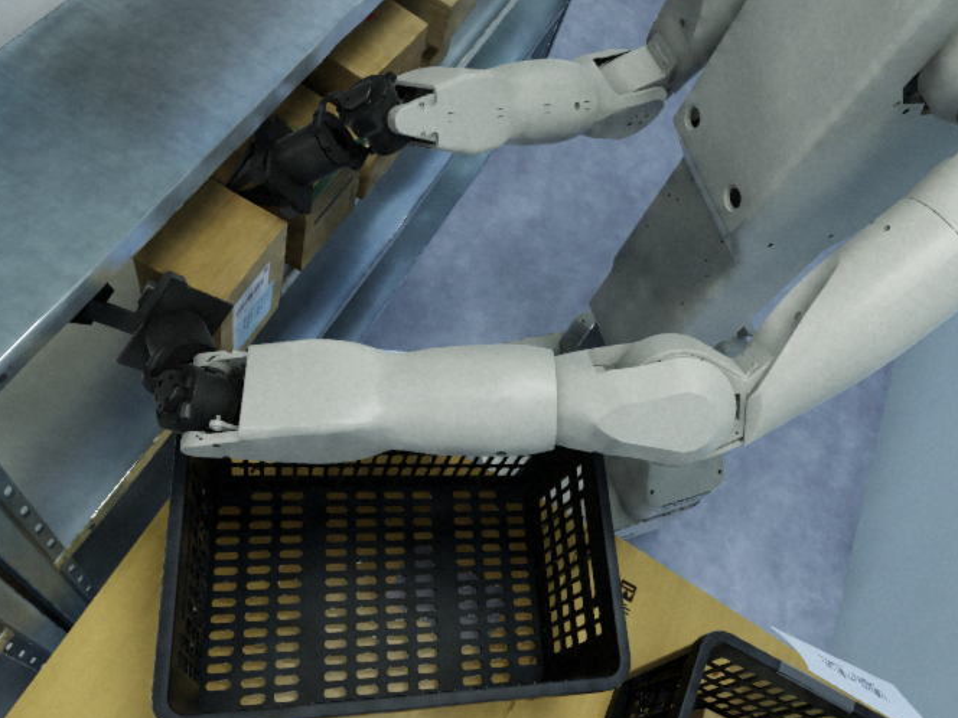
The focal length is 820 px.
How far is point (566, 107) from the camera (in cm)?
102.6
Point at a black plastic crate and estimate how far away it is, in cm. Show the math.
Position in the image: (189, 558)
Edges: (161, 581), (623, 596)
Size in the image = sqrt((623 - 161)^2 + (596 - 581)^2) = 462 px
Real size ≈ 48.1 cm
Distance from the camera = focal length * real size / size in the image = 820 * 48.1 / 462 = 85.4 cm
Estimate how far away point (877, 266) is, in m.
0.721
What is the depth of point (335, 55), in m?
1.022
